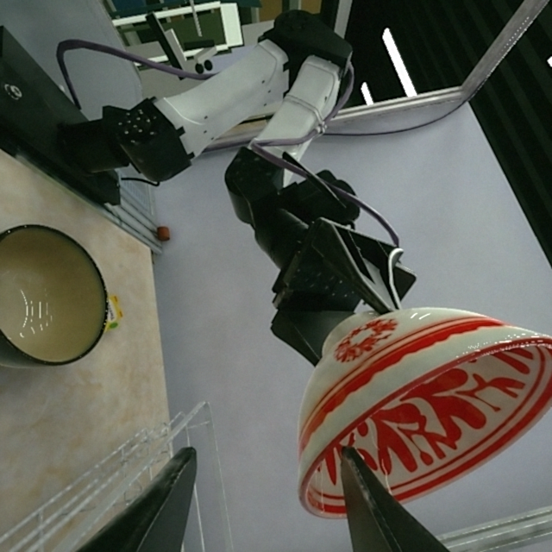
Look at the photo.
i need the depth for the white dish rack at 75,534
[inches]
5.5 in
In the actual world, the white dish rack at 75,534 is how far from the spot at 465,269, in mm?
782 mm
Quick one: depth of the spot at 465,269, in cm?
62.5 cm
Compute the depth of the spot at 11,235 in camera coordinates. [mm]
207 mm
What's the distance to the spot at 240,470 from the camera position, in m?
0.533 m
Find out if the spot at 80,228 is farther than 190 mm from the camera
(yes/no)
yes
